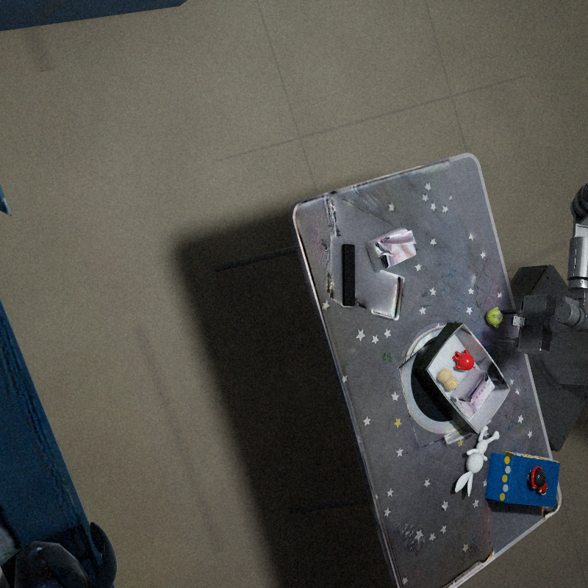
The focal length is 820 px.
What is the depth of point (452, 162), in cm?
245.8
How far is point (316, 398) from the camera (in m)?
2.99
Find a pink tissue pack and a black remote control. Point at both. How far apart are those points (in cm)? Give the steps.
Pink tissue pack: at (395, 240), depth ~ 221.8 cm
Black remote control: at (346, 287), depth ~ 218.2 cm
Gap across the image ~ 18.1 cm
Depth gap = 221.8 - 218.2 = 3.6 cm
Total distance = sqrt(gap across the image**2 + depth gap**2) = sqrt(18.1**2 + 3.6**2) = 18.5 cm
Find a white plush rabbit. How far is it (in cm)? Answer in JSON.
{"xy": [475, 462], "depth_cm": 241.7}
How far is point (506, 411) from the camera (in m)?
2.57
